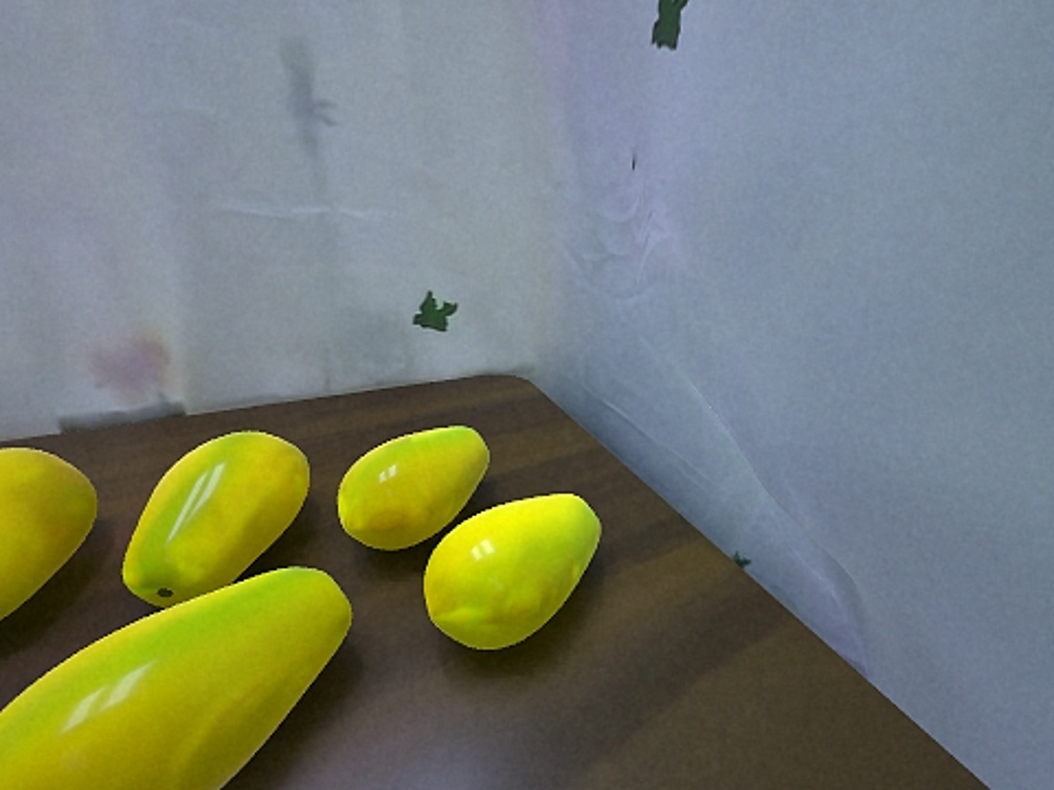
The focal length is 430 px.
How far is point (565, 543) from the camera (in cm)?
21.7
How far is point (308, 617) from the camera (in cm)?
17.7
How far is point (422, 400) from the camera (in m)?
0.461
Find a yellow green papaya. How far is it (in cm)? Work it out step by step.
Pixel: (253, 508)
Edge pixels: (167, 472), (254, 559)
Size in pixels = √((254 - 167)² + (559 - 472)²) = 123 px
Physical size ≈ 6.5 cm
Depth = focal length × physical size / size in pixels = 430 × 6.5 / 123 = 22.7 cm
